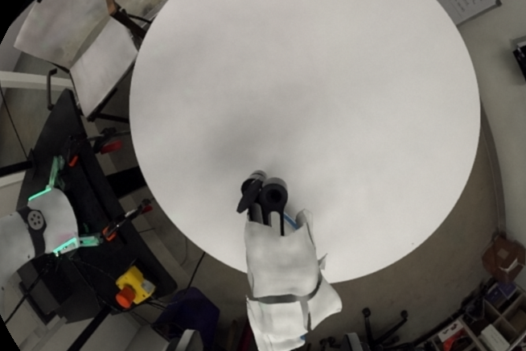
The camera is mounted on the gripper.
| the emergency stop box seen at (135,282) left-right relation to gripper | Left. |
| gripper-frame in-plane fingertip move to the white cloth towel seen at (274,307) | 0.001 metres to the left and 0.050 metres down. |
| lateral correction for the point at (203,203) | Left. |
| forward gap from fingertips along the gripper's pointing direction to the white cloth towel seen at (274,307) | 0.071 metres. |
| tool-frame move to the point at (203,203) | 0.167 metres to the left, 0.026 metres down and 0.345 metres forward. |
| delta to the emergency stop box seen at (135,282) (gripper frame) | 0.312 metres to the left, 0.176 metres down and 0.221 metres forward. |
